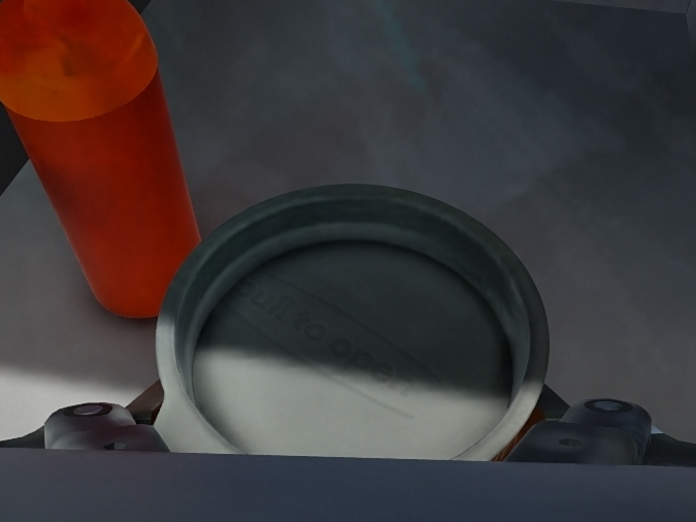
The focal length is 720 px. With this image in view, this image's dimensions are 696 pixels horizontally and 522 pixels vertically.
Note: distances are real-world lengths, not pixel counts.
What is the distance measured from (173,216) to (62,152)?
0.037 m

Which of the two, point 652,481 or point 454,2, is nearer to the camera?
point 652,481

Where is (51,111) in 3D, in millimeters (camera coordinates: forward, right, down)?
(148, -61, -31)

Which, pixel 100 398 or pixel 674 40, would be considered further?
pixel 674 40

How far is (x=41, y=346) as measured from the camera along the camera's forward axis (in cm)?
20.8

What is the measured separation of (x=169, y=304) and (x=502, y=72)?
20.8 centimetres

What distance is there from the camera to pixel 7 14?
14.7cm

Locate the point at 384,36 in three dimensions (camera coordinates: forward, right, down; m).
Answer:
(0.308, 0.015, -0.096)

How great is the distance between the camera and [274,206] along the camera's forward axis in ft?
0.456

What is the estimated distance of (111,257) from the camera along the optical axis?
18.8cm

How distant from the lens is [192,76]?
0.956ft

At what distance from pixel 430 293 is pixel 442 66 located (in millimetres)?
176

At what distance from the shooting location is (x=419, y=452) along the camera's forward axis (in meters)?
0.119

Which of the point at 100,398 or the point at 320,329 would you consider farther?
the point at 100,398

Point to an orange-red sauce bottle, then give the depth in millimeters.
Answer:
(147, 229), 184 millimeters

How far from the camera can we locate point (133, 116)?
0.517ft

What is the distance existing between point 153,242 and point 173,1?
18.4 cm

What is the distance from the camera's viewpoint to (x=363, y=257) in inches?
5.80
